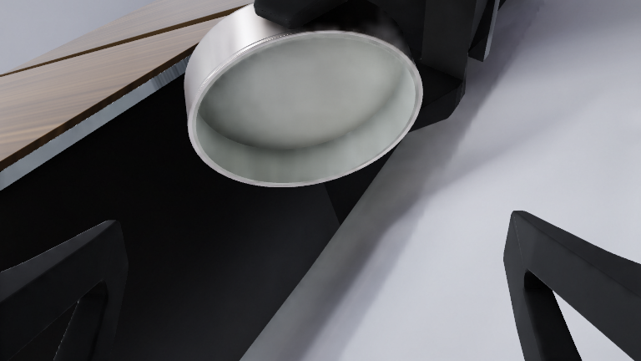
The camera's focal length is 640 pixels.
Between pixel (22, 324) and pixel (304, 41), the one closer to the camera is pixel (22, 324).
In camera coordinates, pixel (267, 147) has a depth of 24 centimetres.
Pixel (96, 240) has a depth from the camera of 13 centimetres.
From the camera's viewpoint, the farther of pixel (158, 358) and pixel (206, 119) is pixel (158, 358).
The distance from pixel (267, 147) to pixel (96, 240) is 12 centimetres.
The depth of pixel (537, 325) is 13 centimetres.
